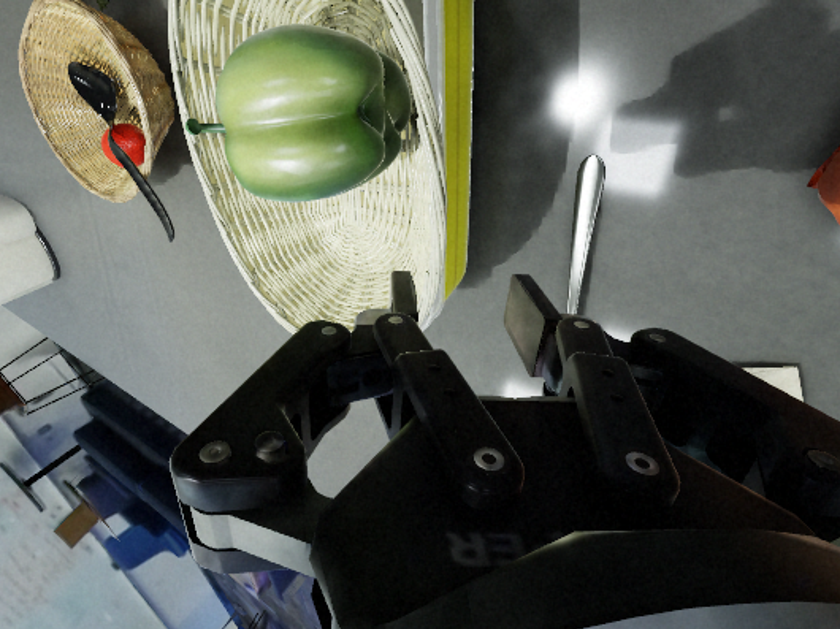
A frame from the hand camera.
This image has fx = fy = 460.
In the end effector's frame, what displacement reaches the green bell pepper seen at 287,91?
(a) 7 centimetres right, 7 centimetres down, 5 centimetres forward
(b) 7 centimetres left, 7 centimetres up, 5 centimetres forward
(c) 7 centimetres left, 7 centimetres down, 5 centimetres forward
(d) 7 centimetres right, 7 centimetres up, 5 centimetres forward
b

The silver utensil seen at 582,241 - right of the hand or not?
(a) No
(b) Yes
b

What distance is the spot at 346,122 from the robot's fingertips?
(a) 6 centimetres
(b) 9 centimetres
(c) 13 centimetres
(d) 19 centimetres
b

